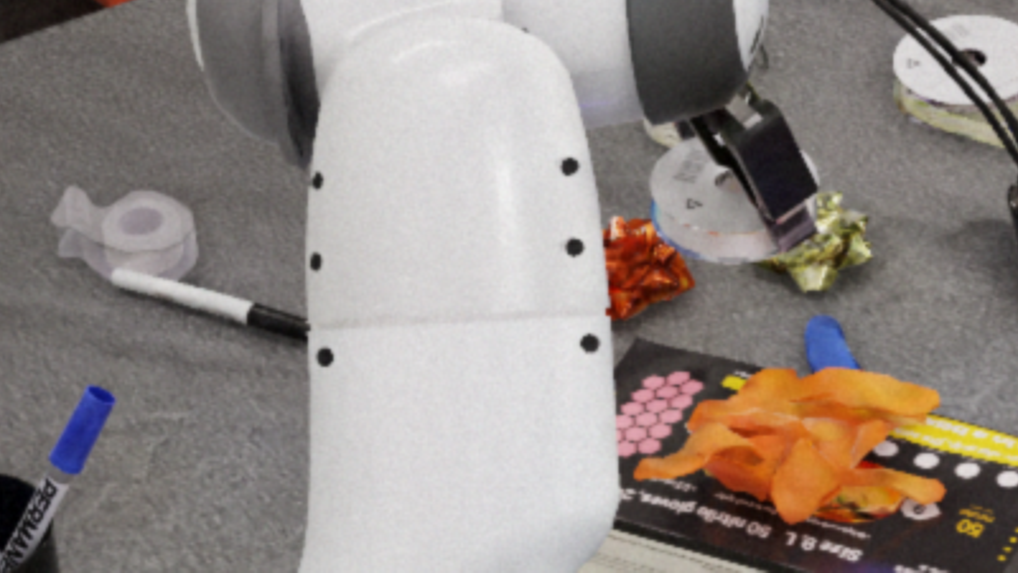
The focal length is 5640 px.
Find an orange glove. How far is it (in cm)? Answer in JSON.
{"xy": [830, 408], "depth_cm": 275.1}
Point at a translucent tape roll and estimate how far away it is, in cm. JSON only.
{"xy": [105, 240], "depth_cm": 297.5}
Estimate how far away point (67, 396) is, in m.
2.909
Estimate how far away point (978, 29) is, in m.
3.088
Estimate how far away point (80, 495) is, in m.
2.843
